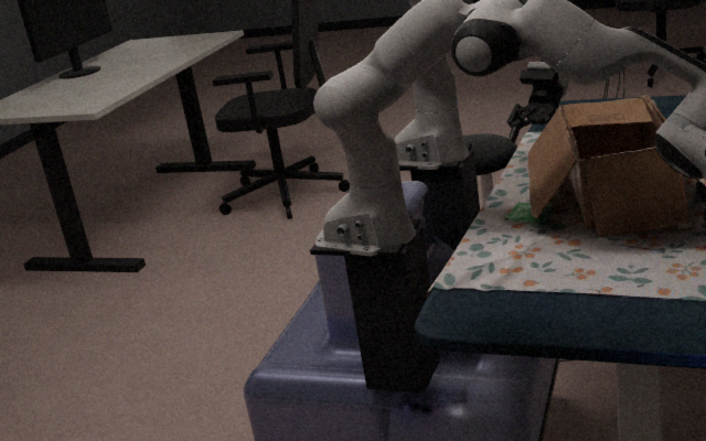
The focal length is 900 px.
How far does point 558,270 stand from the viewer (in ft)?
5.658

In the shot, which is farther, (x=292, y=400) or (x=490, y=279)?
(x=292, y=400)

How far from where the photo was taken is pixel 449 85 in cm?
228.8

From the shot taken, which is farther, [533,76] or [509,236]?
[533,76]

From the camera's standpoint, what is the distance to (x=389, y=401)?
2105mm

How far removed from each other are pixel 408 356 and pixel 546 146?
577 millimetres

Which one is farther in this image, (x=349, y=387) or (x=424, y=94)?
(x=424, y=94)

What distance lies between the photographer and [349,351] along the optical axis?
7.476 feet

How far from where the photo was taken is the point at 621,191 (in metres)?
1.811

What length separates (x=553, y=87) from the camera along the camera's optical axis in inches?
87.81

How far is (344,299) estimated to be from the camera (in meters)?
2.232

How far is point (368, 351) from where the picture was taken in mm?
2046

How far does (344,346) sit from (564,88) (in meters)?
0.854

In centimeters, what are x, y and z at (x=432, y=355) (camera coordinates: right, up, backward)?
(18.8, -31.7, -210.4)

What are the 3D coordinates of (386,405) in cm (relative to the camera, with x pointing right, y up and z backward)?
(7.9, -43.5, -210.9)

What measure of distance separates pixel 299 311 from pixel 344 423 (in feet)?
1.512

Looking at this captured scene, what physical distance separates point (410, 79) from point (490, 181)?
158.1 centimetres

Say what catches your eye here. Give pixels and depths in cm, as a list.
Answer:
- cardboard box [616,154]: 179.5 cm
